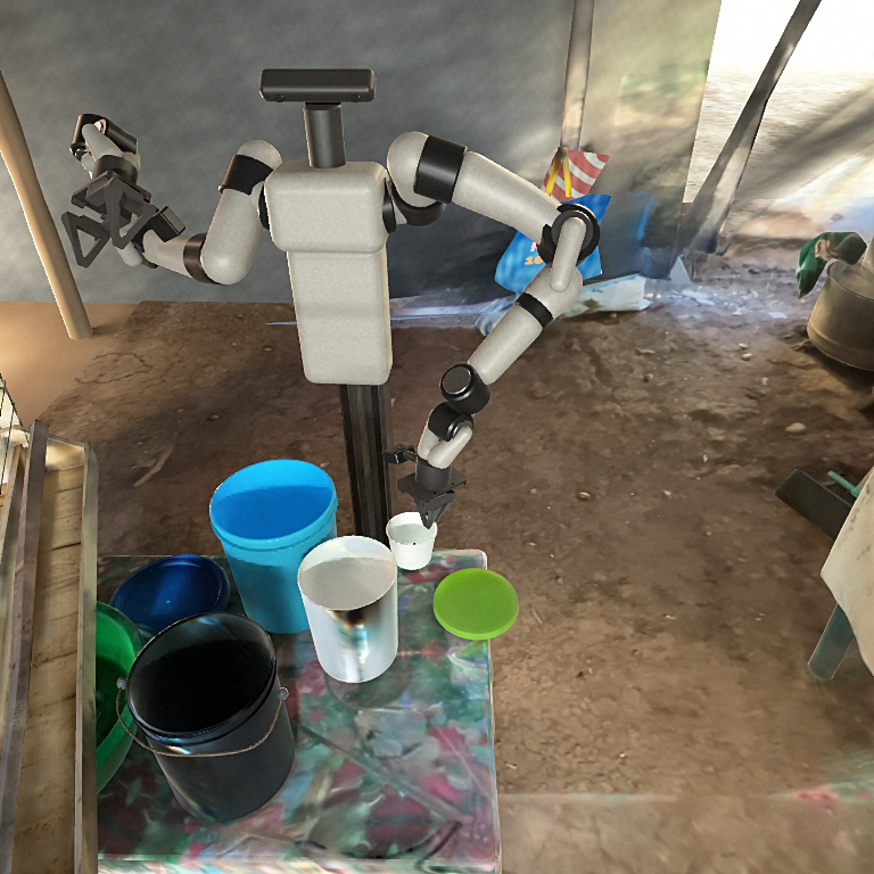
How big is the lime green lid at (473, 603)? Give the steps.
Actual size: about 13.7 cm
Opposite edges: (432, 603), (518, 603)
Size in pixels = 518 - 432 = 86 px
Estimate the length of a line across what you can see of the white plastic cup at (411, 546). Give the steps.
Actual size: about 9.9 cm
Opposite edges: (411, 512), (411, 570)
Size in pixels = 570 - 512 = 58 px
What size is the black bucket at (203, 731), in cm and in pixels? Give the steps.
Actual size: about 24.8 cm
Opposite edges: (160, 631), (277, 792)
Size in pixels = sqrt((277 - 160)^2 + (792 - 631)^2) = 199 px
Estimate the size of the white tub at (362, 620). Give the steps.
Actual size: about 20.7 cm
Opposite edges: (346, 536), (349, 682)
Size in pixels = sqrt((349 - 346)^2 + (682 - 536)^2) = 146 px
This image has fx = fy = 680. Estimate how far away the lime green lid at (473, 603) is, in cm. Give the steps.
Distance from the camera = focal length * actual size / size in pixels = 680 * 13.7 / 86 = 108.3 cm
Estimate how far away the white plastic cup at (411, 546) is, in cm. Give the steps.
Distance from the camera = focal length * actual size / size in pixels = 680 * 9.9 / 58 = 116.1 cm
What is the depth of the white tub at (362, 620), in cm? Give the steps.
Distance from the camera = focal length * actual size / size in pixels = 680 * 20.7 / 146 = 96.4 cm
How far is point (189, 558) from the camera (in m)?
1.157
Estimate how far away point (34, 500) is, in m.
0.994
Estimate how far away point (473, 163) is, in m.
1.003
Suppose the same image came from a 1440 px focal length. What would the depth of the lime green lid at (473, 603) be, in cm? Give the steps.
Distance from the camera = focal length * actual size / size in pixels = 1440 * 13.7 / 86 = 229.4 cm
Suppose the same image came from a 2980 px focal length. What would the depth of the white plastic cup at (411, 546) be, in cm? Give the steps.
Distance from the camera = focal length * actual size / size in pixels = 2980 * 9.9 / 58 = 508.7 cm
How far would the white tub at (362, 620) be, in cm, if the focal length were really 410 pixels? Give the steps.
Distance from the camera = focal length * actual size / size in pixels = 410 * 20.7 / 146 = 58.1 cm
